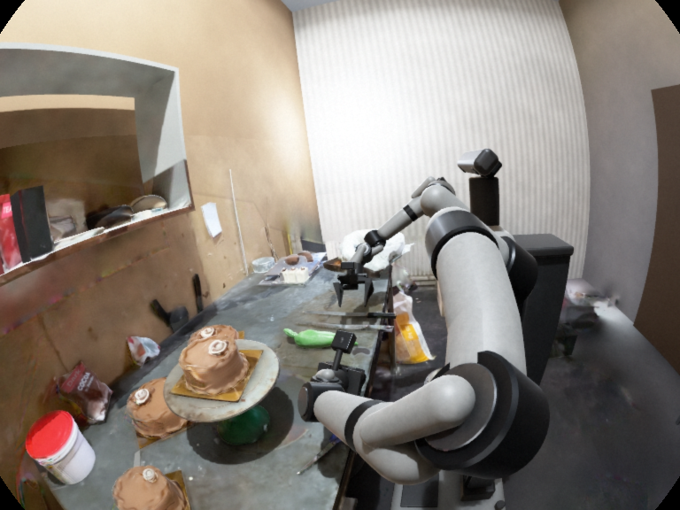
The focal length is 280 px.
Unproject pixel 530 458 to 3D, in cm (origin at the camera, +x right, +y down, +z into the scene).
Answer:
(12.8, 13.7, 12.1)

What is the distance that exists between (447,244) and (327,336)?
63.5 centimetres

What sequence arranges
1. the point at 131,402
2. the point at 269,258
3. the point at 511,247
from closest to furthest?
1. the point at 511,247
2. the point at 131,402
3. the point at 269,258

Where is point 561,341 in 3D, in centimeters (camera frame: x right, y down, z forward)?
(161.4, 62.8, 151.8)

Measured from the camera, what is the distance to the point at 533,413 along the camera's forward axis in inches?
4.92

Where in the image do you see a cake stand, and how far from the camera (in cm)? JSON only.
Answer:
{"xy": [251, 424], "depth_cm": 54.4}

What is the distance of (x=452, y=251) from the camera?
27.7 centimetres

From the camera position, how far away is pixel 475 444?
122 millimetres

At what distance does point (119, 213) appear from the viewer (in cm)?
70.6

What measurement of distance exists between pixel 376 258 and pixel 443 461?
1.17 m

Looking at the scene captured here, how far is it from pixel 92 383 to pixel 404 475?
0.92 metres

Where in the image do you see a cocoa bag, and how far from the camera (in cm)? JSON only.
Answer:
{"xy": [81, 387], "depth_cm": 50.5}

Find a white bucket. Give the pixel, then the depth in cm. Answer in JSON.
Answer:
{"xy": [82, 438], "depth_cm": 37.7}

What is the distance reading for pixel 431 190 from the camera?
0.63 meters

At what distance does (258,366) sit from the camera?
0.55m

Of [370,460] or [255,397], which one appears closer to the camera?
[370,460]

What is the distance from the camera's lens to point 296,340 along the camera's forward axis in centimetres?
86.7

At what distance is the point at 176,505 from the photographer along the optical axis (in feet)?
1.02

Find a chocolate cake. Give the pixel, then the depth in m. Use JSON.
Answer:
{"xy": [228, 368], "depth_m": 0.478}

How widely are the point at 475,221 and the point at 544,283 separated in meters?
0.30
